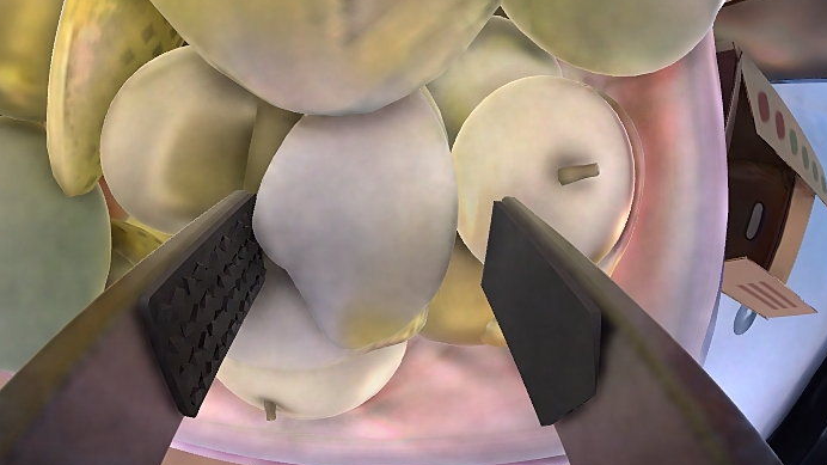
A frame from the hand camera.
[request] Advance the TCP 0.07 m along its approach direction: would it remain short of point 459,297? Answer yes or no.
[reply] No.
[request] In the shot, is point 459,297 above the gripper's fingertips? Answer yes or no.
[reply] No.
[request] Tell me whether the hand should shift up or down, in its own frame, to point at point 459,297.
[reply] For pointing at point 459,297, the required vertical shift in gripper coordinates is down.
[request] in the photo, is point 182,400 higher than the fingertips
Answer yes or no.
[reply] No.
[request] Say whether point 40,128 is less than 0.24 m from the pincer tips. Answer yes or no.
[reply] Yes.
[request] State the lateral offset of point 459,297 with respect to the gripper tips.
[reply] I'd say 0.034 m right.
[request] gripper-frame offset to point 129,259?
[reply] It's 0.105 m left, 0.023 m down and 0.030 m forward in the gripper's frame.
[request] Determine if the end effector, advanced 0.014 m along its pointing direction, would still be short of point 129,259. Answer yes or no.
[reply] Yes.
